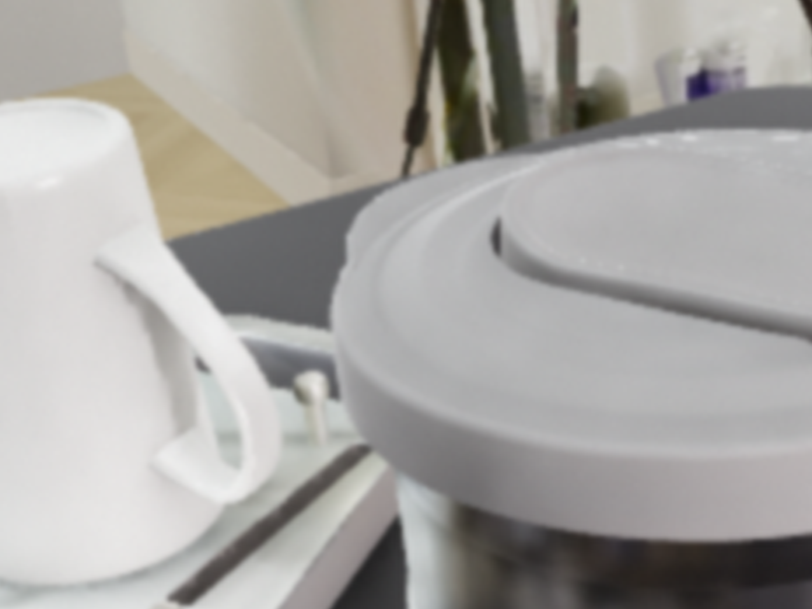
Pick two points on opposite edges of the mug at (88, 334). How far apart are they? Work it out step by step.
Actual size ≈ 14.4 cm
Opposite edges: (38, 98), (138, 570)
Apparent size = √((138 − 38)² + (570 − 98)²) = 482 px
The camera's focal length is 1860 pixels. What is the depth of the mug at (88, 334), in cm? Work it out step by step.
Depth = focal length × actual size ÷ apparent size = 1860 × 14.4 ÷ 482 = 55.6 cm
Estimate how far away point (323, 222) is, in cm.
84.5
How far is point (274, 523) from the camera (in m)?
0.589
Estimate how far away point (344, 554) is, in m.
0.579
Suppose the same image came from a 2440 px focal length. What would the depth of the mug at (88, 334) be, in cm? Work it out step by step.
Depth = focal length × actual size ÷ apparent size = 2440 × 14.4 ÷ 482 = 72.9 cm
